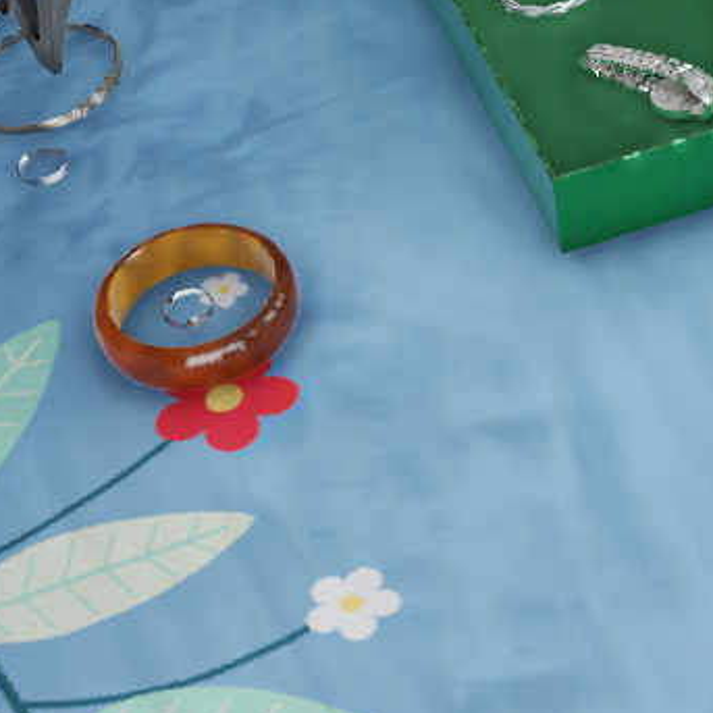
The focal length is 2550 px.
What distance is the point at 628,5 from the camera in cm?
99.9

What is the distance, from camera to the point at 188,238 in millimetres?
923

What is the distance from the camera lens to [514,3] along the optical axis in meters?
1.005

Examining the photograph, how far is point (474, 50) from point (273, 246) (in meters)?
0.116

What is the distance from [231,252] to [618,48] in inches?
6.63

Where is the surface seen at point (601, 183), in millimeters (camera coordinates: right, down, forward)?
(86, -60, 893)

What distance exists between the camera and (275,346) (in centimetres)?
88.7

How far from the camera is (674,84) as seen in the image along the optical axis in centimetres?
95.2

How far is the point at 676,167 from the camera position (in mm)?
897

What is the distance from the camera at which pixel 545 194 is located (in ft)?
2.970

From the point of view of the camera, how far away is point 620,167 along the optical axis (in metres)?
0.890

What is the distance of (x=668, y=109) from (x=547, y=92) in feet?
0.165

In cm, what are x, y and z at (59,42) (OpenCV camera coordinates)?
(-11.2, -11.8, 95.4)
